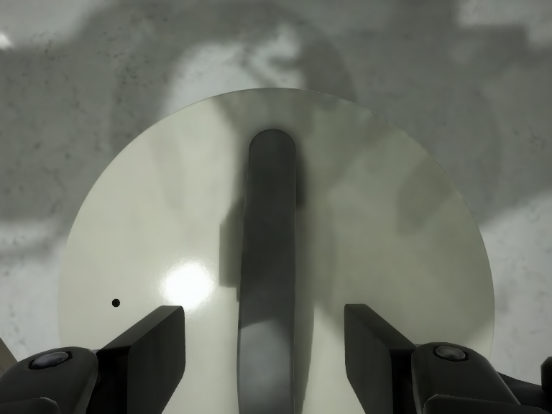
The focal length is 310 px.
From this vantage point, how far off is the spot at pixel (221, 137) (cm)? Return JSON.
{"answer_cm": 14.8}
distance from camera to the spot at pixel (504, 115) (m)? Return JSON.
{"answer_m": 0.263}
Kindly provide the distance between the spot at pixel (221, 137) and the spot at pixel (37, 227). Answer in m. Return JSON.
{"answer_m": 0.219}
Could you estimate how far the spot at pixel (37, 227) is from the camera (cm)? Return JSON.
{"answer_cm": 26.6}
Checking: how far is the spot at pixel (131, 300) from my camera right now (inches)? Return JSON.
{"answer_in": 5.7}
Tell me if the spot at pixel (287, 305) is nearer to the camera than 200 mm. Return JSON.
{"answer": true}
